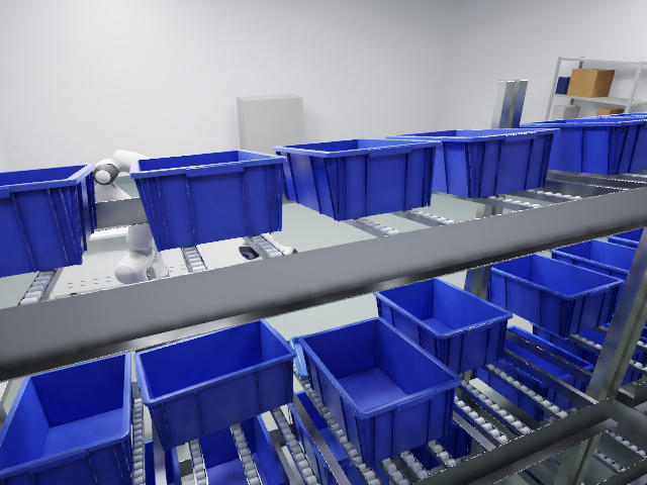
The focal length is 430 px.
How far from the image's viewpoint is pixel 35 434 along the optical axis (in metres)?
1.459

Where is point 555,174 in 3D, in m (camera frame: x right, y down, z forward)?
(0.879, -0.259, 1.638)

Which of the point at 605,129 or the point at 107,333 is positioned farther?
the point at 605,129

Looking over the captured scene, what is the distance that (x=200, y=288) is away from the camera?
2.199 feet

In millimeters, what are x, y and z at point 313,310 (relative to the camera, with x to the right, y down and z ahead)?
(-79, 559, 3542)

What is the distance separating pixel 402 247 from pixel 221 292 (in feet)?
1.106

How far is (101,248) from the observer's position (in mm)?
3178

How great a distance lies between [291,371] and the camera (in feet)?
5.286

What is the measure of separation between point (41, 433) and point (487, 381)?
216.7cm

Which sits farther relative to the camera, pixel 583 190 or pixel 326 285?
pixel 583 190

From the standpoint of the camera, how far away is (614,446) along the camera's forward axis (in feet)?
7.807

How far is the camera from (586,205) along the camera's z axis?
97.3cm

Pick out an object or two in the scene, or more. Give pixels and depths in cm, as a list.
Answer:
- large blue bin (198, 388): 141.4 cm

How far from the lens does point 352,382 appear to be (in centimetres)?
173.6

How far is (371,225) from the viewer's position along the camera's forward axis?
3.817 feet

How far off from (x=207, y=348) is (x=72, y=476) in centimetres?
65.1

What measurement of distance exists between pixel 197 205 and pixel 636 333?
1441 millimetres

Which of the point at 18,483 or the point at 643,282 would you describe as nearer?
the point at 18,483
